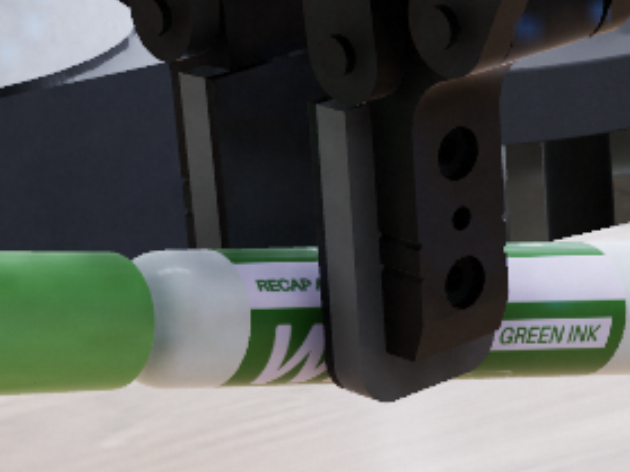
Prompt: Work out how far the green marker cap at (14, 312) is from the camera's viewpoint. Reply in plain English.
Response: The green marker cap at (14, 312) is at a depth of 37.3 cm.

Prompt: Camera-to-surface at (125, 147) range? Reply in plain English.
Response: The depth of the surface at (125, 147) is 97.6 cm.

Prompt: Are the camera and the surface at (572, 73) less than 300 cm apart? True or false?
Response: true

Prompt: What's the z-distance of the surface at (290, 14) from the camera? Reply in plain English.
Response: The distance from the camera to the surface at (290, 14) is 41.5 cm.

